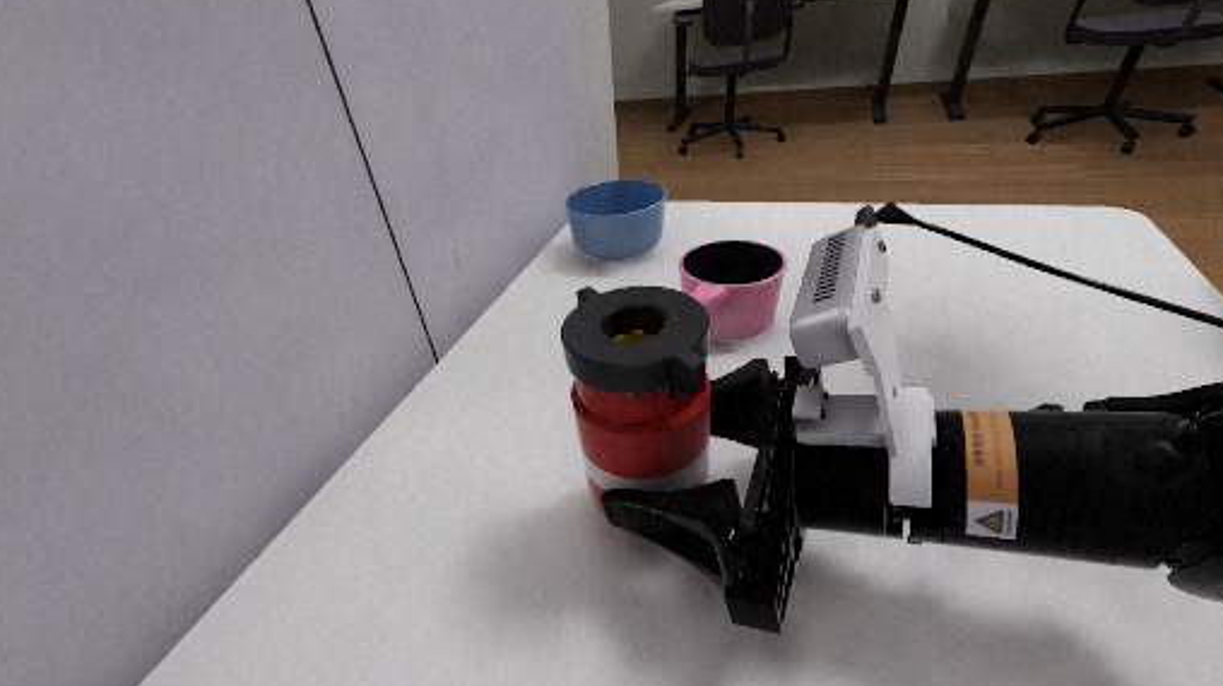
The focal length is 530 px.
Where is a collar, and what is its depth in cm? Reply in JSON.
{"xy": [600, 362], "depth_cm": 22.2}
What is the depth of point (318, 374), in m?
0.371
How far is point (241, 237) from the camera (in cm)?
30.6
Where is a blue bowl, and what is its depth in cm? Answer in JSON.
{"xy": [612, 205], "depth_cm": 64.2}
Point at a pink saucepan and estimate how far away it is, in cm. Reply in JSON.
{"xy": [723, 265], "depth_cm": 48.4}
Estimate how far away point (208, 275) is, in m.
0.292
